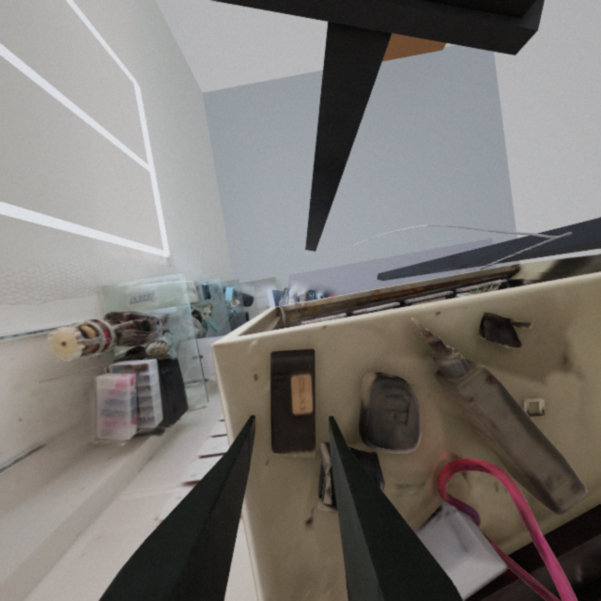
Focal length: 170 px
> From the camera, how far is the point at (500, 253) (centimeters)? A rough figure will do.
Around 55 cm.
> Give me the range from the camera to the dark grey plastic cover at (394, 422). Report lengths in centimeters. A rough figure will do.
Roughly 12 cm.
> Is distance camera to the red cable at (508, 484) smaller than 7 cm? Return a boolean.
False
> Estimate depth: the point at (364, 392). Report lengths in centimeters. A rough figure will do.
Roughly 12 cm from the viewpoint.
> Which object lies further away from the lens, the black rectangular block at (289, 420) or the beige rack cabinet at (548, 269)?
It's the beige rack cabinet.
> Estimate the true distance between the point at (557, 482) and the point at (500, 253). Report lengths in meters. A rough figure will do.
Looks like 0.70 m.
